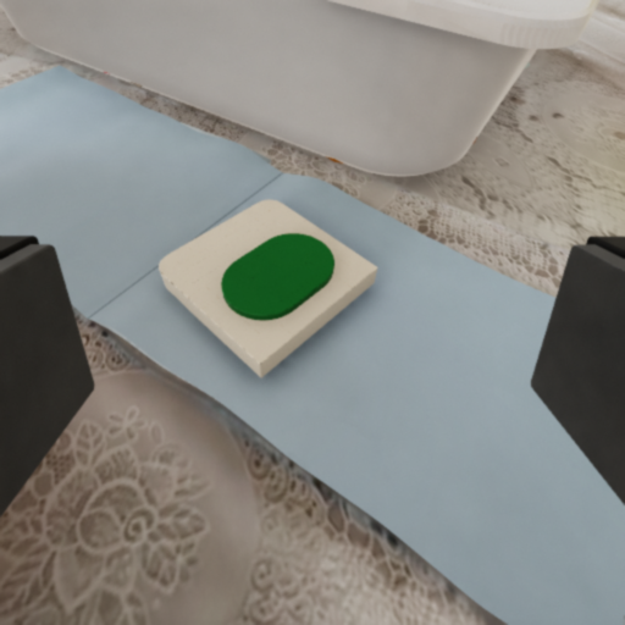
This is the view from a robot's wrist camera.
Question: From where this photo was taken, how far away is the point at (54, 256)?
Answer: about 61 millimeters

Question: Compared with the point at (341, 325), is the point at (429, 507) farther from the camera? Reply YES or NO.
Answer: NO

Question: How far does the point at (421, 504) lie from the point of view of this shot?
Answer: about 126 millimeters

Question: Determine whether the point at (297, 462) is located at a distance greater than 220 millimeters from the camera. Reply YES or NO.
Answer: NO

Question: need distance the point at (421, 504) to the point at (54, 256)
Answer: about 118 millimeters

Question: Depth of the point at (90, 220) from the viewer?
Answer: about 195 millimeters

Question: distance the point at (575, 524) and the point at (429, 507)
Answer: about 44 millimeters

